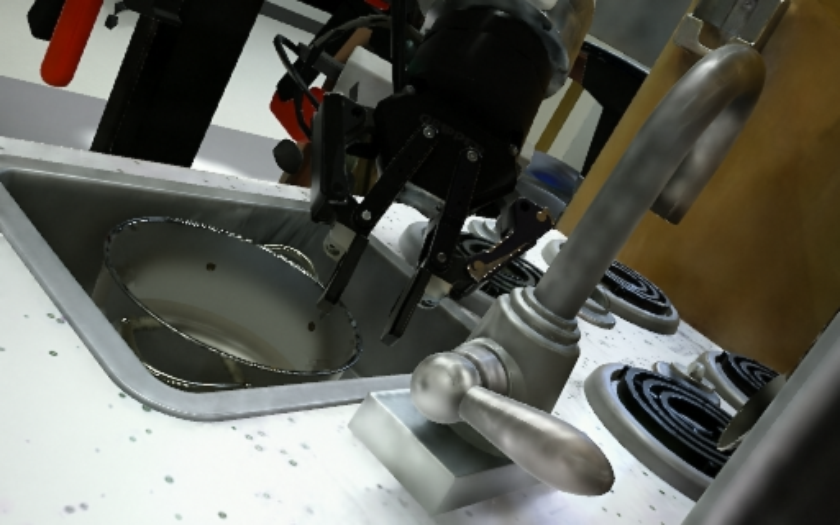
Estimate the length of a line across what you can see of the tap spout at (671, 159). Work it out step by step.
True size ≈ 12.1 cm
Opposite edges: (564, 319), (747, 46)
Size in pixels = √((747 - 564)² + (319 - 46)²) = 329 px
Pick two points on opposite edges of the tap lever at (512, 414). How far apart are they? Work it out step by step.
True size ≈ 7.4 cm
Opposite edges: (420, 363), (613, 470)
Size in pixels = √((613 - 420)² + (470 - 363)²) = 221 px
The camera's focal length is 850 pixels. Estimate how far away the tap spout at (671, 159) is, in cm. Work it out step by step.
Depth = focal length · true size / size in pixels = 850 · 12.1 / 329 = 31.3 cm
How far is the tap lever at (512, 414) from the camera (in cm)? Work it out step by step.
Depth = focal length · true size / size in pixels = 850 · 7.4 / 221 = 28.5 cm
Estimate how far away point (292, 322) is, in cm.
46.1
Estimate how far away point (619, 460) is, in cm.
43.1
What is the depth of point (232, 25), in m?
0.75
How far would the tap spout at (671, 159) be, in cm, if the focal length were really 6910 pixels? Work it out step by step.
Depth = focal length · true size / size in pixels = 6910 · 12.1 / 329 = 254.1 cm
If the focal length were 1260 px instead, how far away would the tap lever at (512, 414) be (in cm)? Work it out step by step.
Depth = focal length · true size / size in pixels = 1260 · 7.4 / 221 = 42.2 cm
